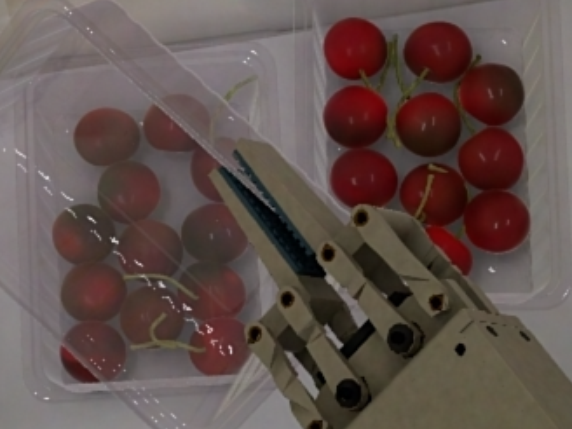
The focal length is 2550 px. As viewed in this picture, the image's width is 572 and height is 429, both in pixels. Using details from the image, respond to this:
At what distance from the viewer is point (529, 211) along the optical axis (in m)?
1.210

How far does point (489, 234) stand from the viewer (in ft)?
3.938

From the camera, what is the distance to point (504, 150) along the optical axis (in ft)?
3.970

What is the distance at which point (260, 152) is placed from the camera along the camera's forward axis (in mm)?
948

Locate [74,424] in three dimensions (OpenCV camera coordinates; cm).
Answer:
(-10.0, 9.9, 120.3)

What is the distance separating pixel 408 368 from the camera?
885 millimetres

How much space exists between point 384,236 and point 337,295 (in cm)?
4.7

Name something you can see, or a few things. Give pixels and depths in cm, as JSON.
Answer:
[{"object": "red cherries", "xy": [429, 126], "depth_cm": 121.4}]

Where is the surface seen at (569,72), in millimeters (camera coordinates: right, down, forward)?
(138, -69, 1253)

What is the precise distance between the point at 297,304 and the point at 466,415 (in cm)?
8.3

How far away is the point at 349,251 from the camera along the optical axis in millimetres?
914

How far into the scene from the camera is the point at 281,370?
0.920 m

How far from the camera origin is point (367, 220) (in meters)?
0.906
